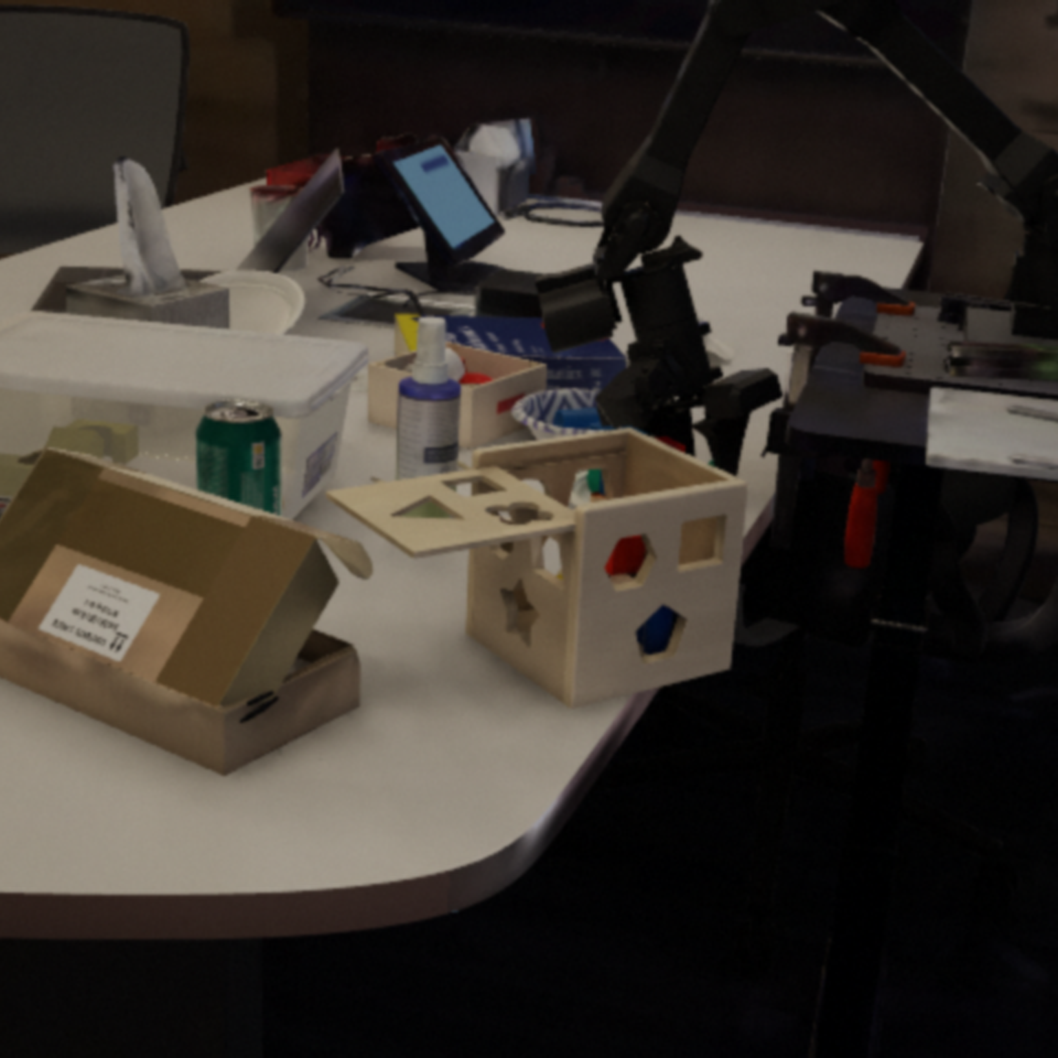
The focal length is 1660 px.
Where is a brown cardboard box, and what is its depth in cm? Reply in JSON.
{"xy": [45, 609], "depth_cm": 107.5}
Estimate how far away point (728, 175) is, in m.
2.977
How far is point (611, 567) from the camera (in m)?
1.225
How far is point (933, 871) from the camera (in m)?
2.379
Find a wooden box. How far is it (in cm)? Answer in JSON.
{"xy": [671, 497], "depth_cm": 110.6}
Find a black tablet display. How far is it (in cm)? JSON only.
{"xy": [437, 175], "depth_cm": 232.9}
